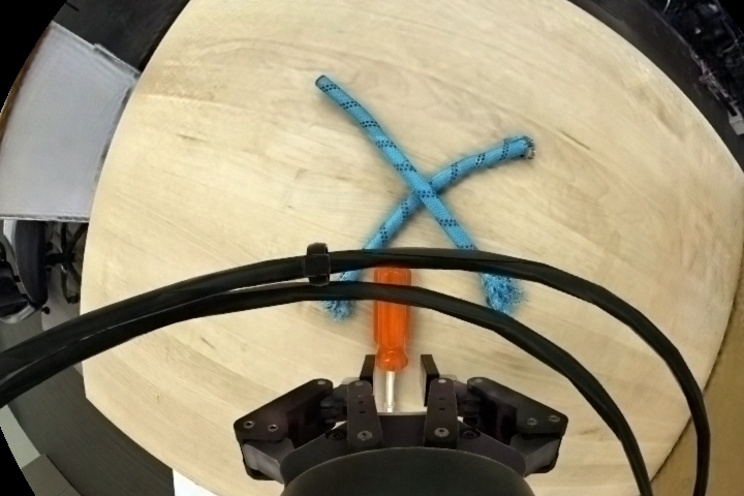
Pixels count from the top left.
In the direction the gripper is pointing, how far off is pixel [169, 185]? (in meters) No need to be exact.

~0.06 meters.

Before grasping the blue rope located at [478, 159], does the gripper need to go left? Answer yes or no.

No.

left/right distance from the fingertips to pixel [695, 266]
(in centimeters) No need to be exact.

Right by 43 centimeters.

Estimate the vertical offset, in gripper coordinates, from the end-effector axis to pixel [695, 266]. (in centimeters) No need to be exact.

Up by 7 centimeters.

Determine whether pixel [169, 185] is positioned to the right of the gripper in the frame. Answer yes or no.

No.

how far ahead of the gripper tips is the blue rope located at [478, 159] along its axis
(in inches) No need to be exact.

~2 inches.

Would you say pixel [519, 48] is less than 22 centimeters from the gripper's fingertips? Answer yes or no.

No.

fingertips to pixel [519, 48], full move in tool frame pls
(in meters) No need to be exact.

Right by 0.13 meters, up by 0.30 meters and forward by 0.06 meters.

